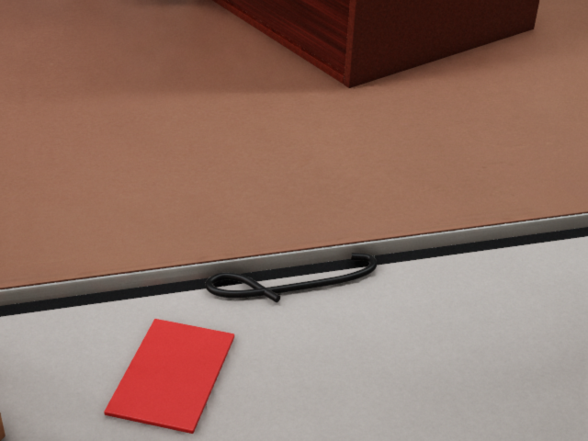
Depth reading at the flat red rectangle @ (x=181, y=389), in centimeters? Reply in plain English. Maybe 65.5 centimetres.
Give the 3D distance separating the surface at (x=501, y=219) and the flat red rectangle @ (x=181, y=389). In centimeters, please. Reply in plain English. Around 33.7 centimetres, point to point.
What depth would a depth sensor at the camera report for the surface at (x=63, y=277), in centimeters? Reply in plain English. Maybe 73.7 centimetres.
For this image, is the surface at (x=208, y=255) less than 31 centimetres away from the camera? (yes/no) no
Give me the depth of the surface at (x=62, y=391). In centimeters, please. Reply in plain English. About 65.5 centimetres from the camera.
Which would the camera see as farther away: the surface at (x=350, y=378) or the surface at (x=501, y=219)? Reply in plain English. The farther one is the surface at (x=501, y=219).
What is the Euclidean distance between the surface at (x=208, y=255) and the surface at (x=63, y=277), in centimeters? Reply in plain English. Roughly 11.8 centimetres in a straight line.
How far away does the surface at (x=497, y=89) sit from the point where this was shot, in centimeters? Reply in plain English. 102.7 centimetres, roughly.
